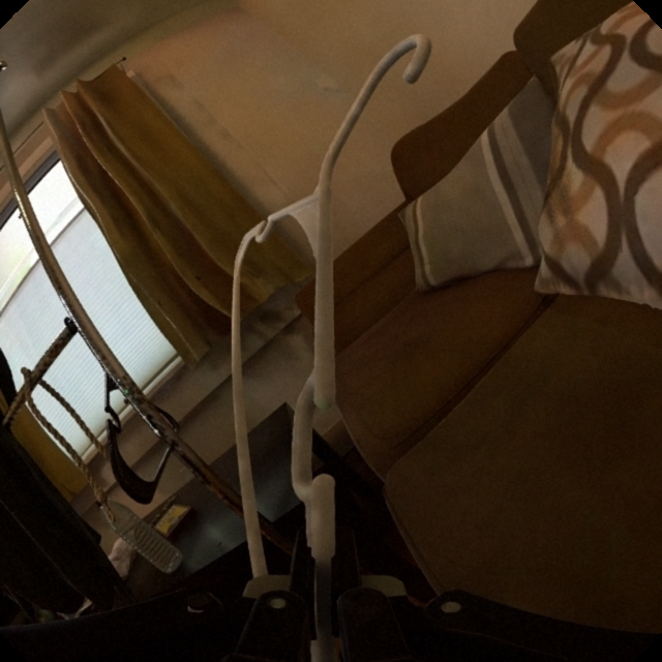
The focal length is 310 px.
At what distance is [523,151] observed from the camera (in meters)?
0.399

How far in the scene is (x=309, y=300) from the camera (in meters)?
1.063

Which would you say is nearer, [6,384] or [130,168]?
[6,384]

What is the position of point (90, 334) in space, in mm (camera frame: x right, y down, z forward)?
(-309, 5, 313)

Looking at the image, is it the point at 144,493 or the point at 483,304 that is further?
the point at 483,304

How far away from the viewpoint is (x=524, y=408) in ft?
0.844

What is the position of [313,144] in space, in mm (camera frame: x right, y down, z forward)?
(-84, -917, 1326)

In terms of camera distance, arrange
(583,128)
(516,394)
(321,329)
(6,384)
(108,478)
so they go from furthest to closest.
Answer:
(108,478) → (6,384) → (516,394) → (583,128) → (321,329)

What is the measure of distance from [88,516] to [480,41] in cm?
279.8

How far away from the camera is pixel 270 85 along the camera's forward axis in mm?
1263

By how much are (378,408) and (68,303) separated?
47.9 centimetres

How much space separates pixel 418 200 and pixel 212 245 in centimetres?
68.7

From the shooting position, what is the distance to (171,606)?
0.041 metres

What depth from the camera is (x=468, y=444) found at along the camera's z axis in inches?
11.06

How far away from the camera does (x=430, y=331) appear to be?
0.585m

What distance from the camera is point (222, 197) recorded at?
3.635ft

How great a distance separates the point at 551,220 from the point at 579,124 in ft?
0.376
